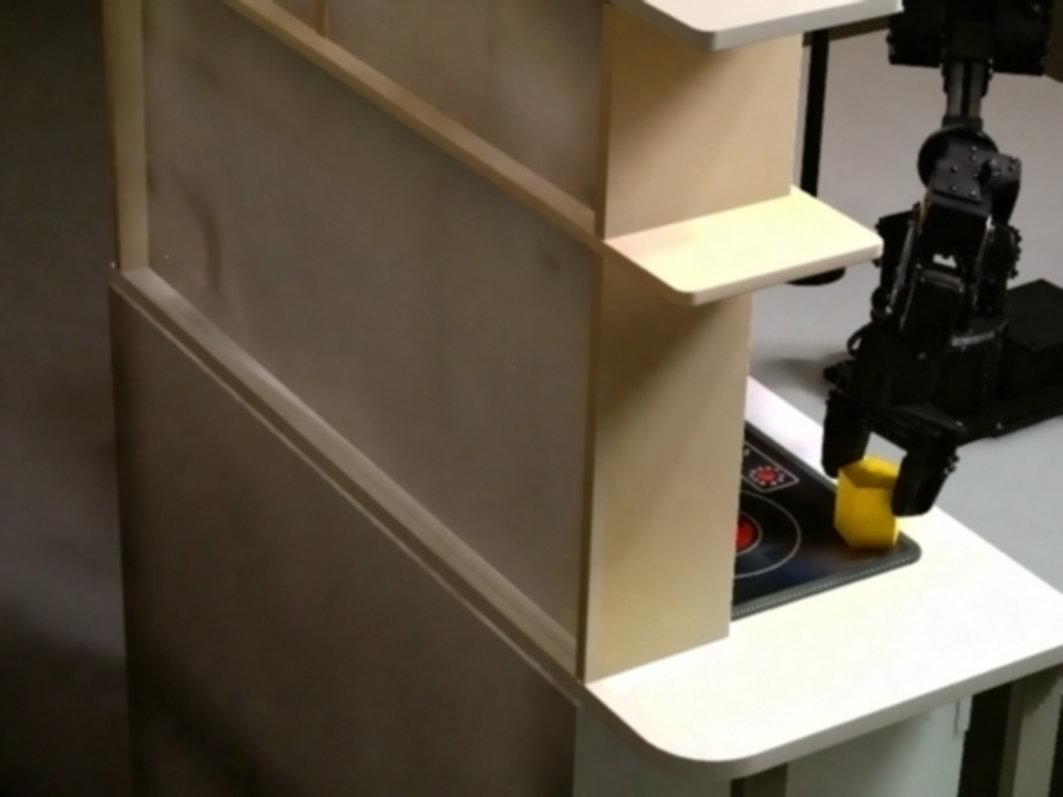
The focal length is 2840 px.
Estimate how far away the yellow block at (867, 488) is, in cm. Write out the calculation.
Real span ≈ 5.4 cm
Opposite edges: (867, 457), (867, 547)
Span in pixels = 547 − 457 = 90 px
Distance = focal length × real span / span in pixels = 2840 × 5.4 / 90 = 170.4 cm
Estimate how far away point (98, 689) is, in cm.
250.4
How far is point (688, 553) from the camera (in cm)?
153.9
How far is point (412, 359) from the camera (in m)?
1.668
